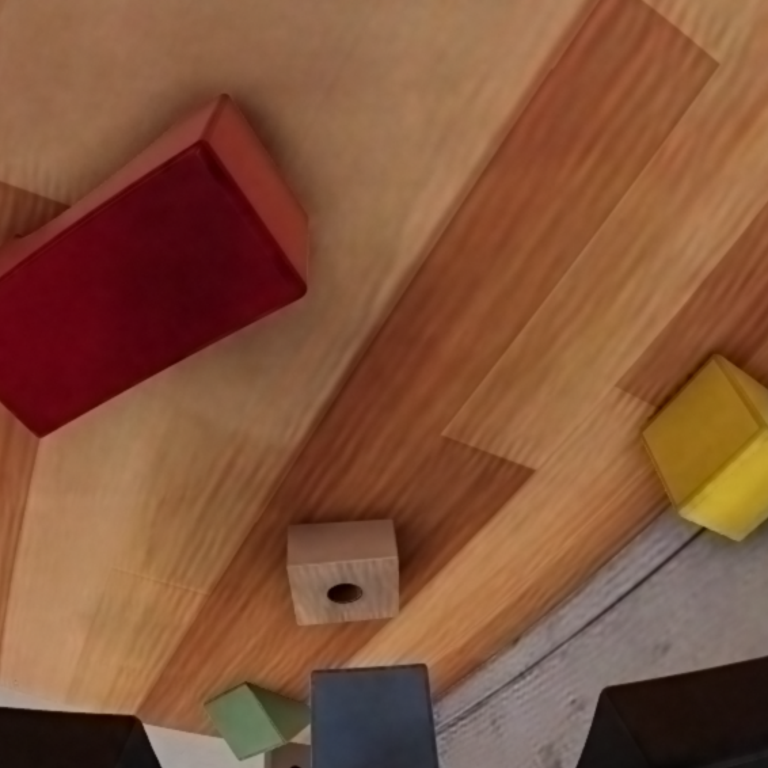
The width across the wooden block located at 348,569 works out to 1.1 inches.
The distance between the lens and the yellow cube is 5.5 inches.
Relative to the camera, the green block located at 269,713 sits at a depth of 9.5 inches.
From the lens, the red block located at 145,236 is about 3.7 inches away.
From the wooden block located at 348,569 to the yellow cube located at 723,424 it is 3.9 inches.
